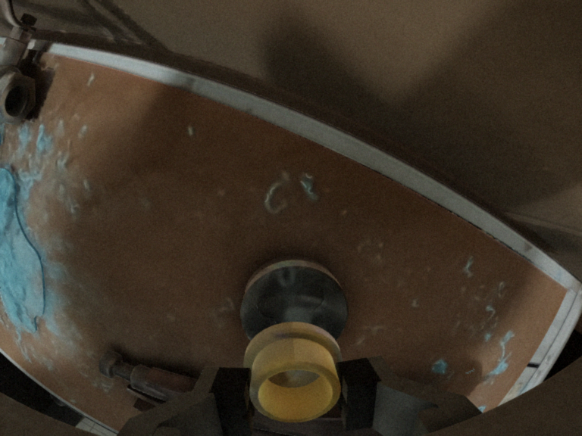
> Is the metal ball valve positioned to the left or right of the gripper in this frame?
left
> To aim straight at the metal ball valve, how far up or down in the end effector's frame should the gripper travel? No need to be exact.
up: 13 cm
> Need depth of the metal ball valve from the camera. No need to be exact.
10 cm
